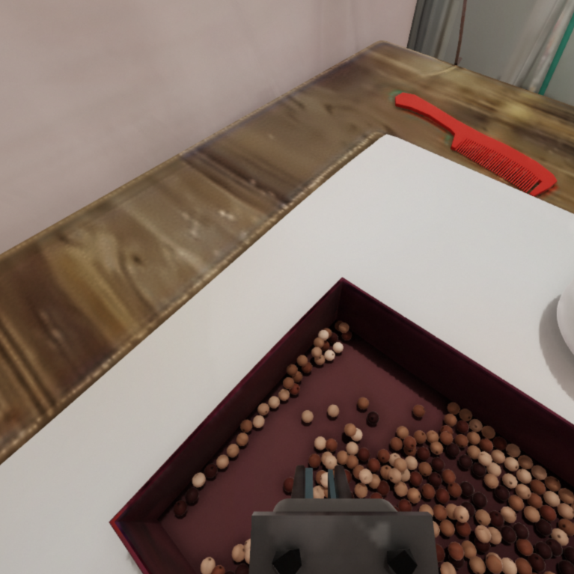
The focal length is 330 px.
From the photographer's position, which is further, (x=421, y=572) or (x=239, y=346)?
(x=239, y=346)

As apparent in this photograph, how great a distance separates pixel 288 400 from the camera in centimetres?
22.9

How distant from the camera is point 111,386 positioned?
245mm

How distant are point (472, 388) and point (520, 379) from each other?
0.062m

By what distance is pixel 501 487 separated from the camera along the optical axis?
186 mm

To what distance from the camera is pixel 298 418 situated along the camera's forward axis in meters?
0.222

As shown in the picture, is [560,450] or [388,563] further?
[560,450]

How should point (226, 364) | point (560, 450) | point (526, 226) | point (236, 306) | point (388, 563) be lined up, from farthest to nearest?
point (526, 226) → point (236, 306) → point (226, 364) → point (560, 450) → point (388, 563)

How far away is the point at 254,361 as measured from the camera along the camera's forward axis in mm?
248

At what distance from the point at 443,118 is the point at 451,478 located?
1.335 ft

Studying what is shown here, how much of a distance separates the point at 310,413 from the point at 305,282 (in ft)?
0.359

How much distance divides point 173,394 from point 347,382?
12.4 centimetres

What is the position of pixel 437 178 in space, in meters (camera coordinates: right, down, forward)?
(0.160, -0.115, 0.339)

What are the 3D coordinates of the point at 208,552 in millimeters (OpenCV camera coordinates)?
(-44, 149, 188)

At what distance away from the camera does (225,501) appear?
20.0 centimetres

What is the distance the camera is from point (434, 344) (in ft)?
0.637

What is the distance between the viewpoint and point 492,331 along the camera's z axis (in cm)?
24.7
